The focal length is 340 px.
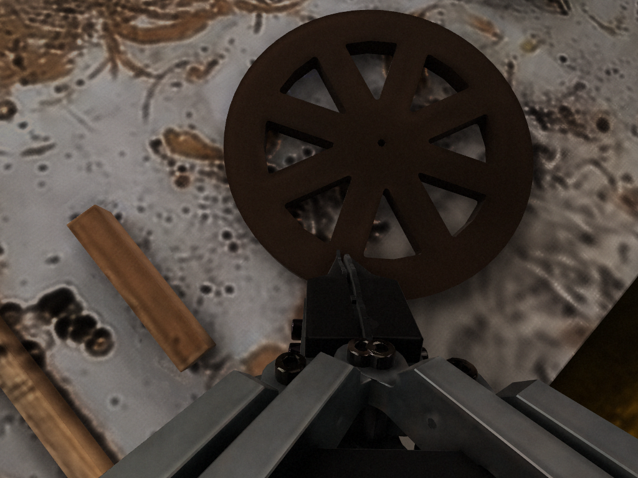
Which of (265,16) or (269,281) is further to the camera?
(265,16)

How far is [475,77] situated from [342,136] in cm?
6.6

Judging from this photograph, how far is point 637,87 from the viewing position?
0.527ft

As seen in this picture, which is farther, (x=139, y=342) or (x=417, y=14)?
(x=417, y=14)

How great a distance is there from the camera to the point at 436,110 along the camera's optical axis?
0.479ft

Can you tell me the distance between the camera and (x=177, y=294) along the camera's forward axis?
0.441 feet

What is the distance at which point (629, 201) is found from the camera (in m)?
0.150

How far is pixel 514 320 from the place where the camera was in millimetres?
138

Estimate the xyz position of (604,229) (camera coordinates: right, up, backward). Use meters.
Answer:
(0.123, 0.004, -0.147)

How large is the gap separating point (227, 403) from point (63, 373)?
0.122m

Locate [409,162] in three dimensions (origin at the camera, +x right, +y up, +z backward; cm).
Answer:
(3.7, 3.2, -14.1)

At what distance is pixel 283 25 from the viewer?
161mm

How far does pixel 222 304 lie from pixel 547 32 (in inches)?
7.80

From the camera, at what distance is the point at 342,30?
0.496 ft

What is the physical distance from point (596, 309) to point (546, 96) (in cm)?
9.8

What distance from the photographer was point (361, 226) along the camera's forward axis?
0.134 meters
